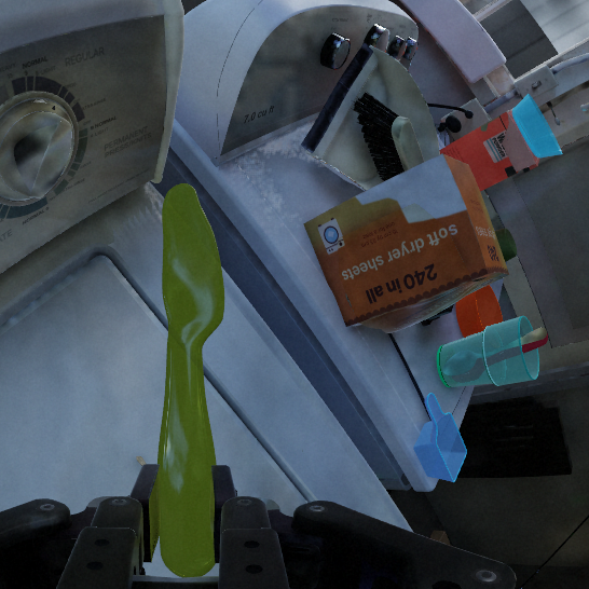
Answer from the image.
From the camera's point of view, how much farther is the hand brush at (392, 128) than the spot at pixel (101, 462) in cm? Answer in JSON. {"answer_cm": 23.4}
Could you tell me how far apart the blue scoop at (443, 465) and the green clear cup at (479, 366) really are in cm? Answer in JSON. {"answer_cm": 14.1}
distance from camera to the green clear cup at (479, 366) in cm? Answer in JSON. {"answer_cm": 52.2}
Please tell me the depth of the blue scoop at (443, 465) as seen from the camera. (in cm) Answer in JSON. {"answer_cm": 47.2}
